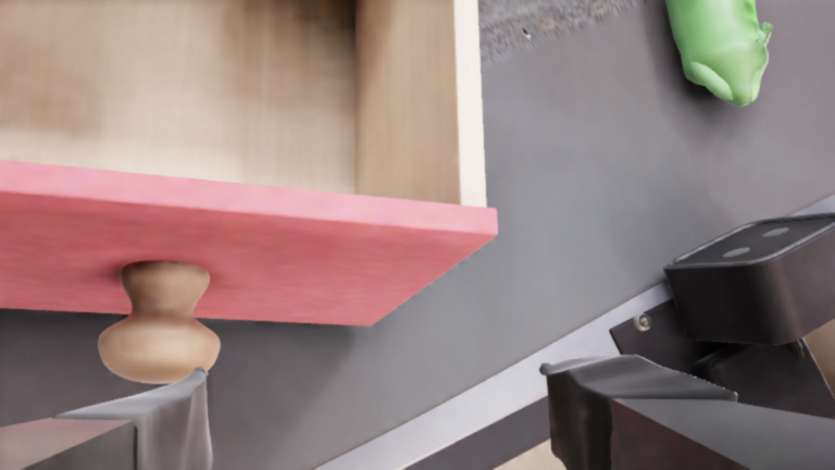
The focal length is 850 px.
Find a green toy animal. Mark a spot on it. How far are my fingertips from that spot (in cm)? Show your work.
Where the fingertips would meet: at (378, 396), depth ≈ 13.0 cm
Green toy animal: at (717, 40), depth ≈ 29.5 cm
Forward = object depth - fingertip depth = 29.5 - 13.0 = 16.5 cm
Right of the fingertips ≈ 11.0 cm
Down from the fingertips ≈ -9.2 cm
Distance = √(forward² + right² + down²) = √(16.5² + 11.0² + (-9.2)²) = 21.9 cm
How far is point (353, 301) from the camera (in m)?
0.211
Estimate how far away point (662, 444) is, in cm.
8.3
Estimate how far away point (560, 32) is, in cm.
30.6
